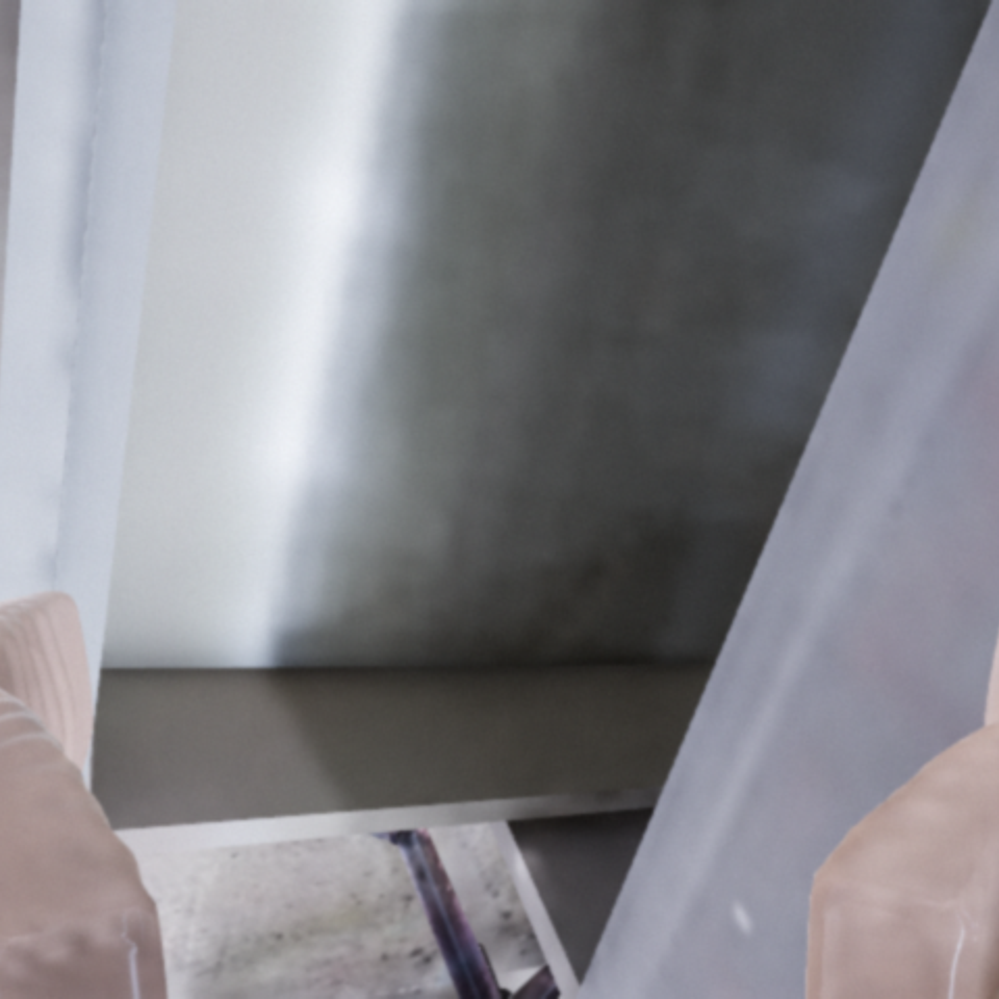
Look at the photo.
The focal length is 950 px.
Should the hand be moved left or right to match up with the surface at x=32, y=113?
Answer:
left
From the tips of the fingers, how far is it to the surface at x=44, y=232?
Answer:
approximately 221 mm
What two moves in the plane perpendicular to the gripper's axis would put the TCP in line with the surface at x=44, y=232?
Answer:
149 mm to the left / 50 mm up
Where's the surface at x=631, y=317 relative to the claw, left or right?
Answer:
right
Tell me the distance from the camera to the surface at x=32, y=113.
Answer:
approximately 260 mm
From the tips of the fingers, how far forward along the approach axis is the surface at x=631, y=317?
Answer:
approximately 379 mm
